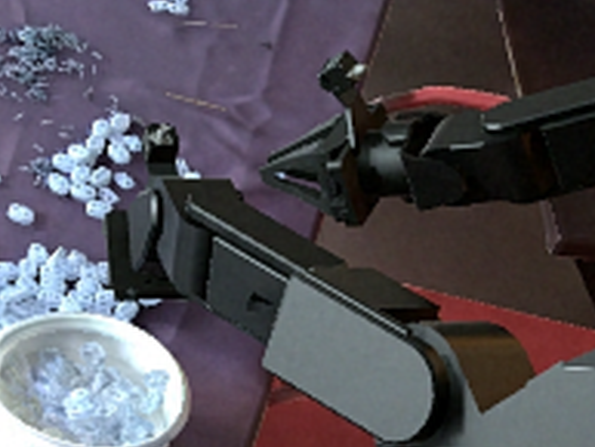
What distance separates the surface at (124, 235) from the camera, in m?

Roughly 3.36 meters.

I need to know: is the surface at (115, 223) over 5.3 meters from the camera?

No.

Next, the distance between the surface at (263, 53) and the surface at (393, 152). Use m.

Roughly 0.30 meters.

